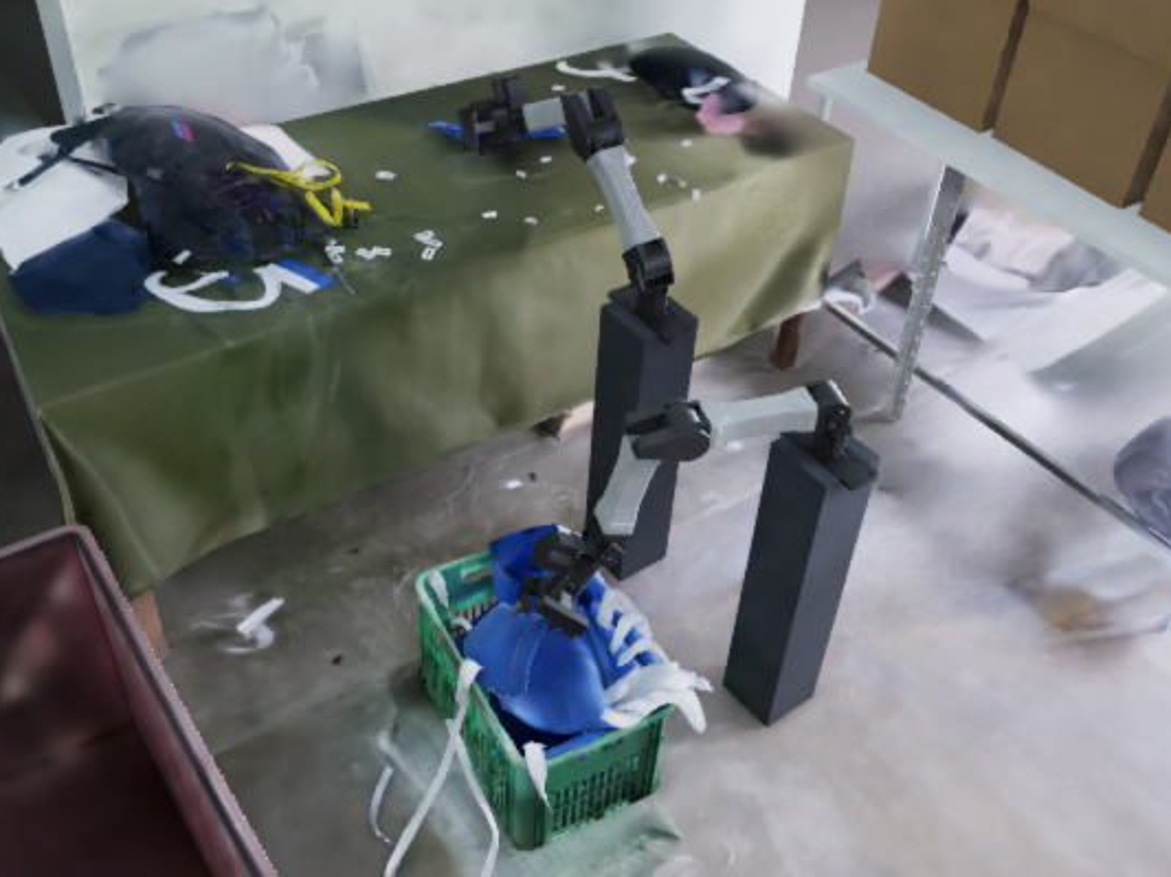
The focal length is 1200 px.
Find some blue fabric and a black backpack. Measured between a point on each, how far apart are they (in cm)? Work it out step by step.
Blue fabric: at (506, 658), depth ≈ 222.7 cm
Black backpack: at (170, 205), depth ≈ 227.5 cm
Gap across the image ≈ 106.2 cm
Depth gap = 227.5 - 222.7 = 4.8 cm
Straight-line distance = sqrt(gap across the image^2 + depth gap^2) = sqrt(106.2^2 + 4.8^2) = 106.3 cm
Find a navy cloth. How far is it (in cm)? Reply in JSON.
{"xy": [49, 280], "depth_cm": 216.6}
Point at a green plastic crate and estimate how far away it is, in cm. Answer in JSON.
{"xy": [517, 823], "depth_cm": 222.2}
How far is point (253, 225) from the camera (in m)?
2.31
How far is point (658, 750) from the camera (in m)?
2.28
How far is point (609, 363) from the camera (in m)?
2.47
